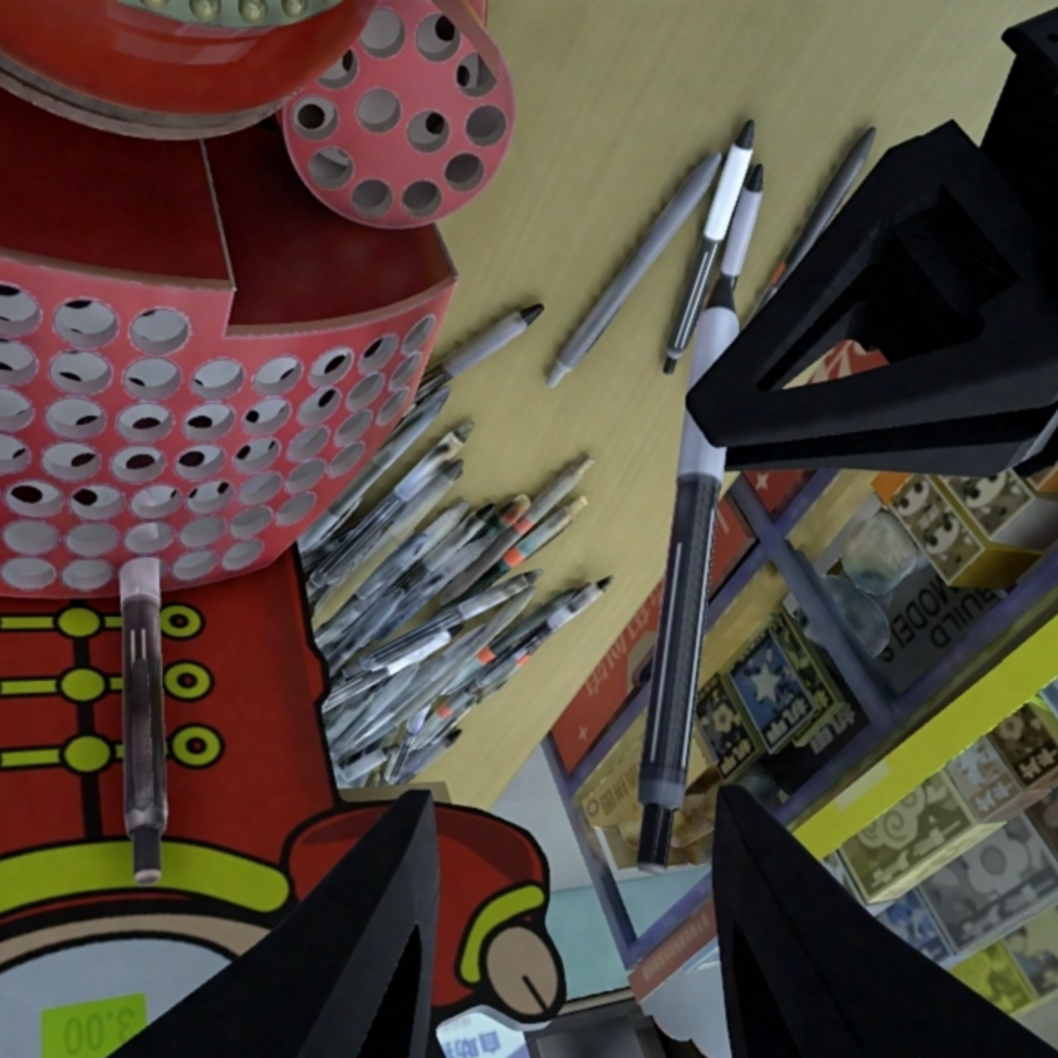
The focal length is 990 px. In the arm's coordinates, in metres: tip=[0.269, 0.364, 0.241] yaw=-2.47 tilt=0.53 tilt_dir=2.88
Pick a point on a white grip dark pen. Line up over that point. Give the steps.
White grip dark pen: at (689, 584)
Going straight down, the gripper lands at: (289, 70)
Offset right in the image ≈ 0.050 m
Offset up in the image ≈ -0.060 m
Image right, in the arm's axes = (cos(yaw), sin(yaw)) = (cos(-2.47), sin(-2.47)) = (-0.783, -0.622)
Image up, in the arm's axes = (-sin(yaw), cos(yaw)) = (0.622, -0.783)
Move = offset right × image right + offset up × image up = 0.050 × (-0.783, -0.622) + (-0.060) × (0.622, -0.783) = (-0.076, 0.016) m
New position = tip + move = (0.269, 0.364) + (-0.076, 0.016) = (0.193, 0.380) m
Distance to move = √((-0.076)² + 0.016²) = 0.078 m
Already lined up (within 0.02 m)? 0.078 ≥ 0.02, so no
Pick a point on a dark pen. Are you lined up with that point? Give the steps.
Dark pen: at (142, 757)
Going straight down, the gripper lands at: (289, 70)
Offset right in the image ≈ -0.081 m
Offset up in the image ≈ -0.116 m
Image right, in the arm's axes = (cos(yaw), sin(yaw)) = (cos(-2.47), sin(-2.47)) = (-0.783, -0.622)
Image up, in the arm's axes = (-sin(yaw), cos(yaw)) = (0.622, -0.783)
Move = offset right × image right + offset up × image up = -0.081 × (-0.783, -0.622) + (-0.116) × (0.622, -0.783) = (-0.009, 0.141) m
New position = tip + move = (0.269, 0.364) + (-0.009, 0.141) = (0.260, 0.505) m
Distance to move = √((-0.009)² + 0.141²) = 0.141 m
Lined up (within 0.02 m)? 0.141 ≥ 0.02, so no
